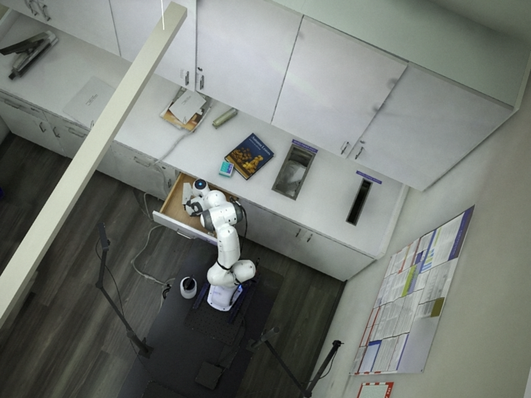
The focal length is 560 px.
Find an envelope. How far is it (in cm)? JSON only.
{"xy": [187, 103], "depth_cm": 349.4}
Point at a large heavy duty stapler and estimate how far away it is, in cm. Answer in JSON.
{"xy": [42, 41], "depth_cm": 344.5}
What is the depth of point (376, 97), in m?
2.411
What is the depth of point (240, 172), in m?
3.373
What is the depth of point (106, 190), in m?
4.170
